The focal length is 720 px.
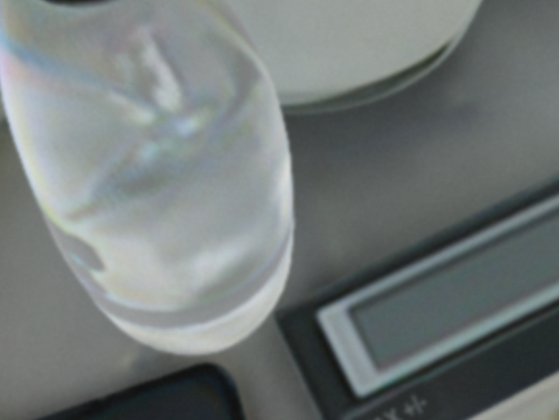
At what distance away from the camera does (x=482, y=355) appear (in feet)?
0.715

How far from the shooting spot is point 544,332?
0.221m

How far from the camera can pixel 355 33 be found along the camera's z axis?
0.742ft

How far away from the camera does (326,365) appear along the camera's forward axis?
0.212 metres

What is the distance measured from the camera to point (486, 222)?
0.739ft

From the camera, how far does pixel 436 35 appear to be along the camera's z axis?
0.833ft

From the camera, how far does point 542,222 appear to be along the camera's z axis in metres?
0.228

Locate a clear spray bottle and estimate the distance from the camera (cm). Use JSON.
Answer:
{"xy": [191, 255], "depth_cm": 16.9}

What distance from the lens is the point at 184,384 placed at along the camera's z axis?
22.5 centimetres
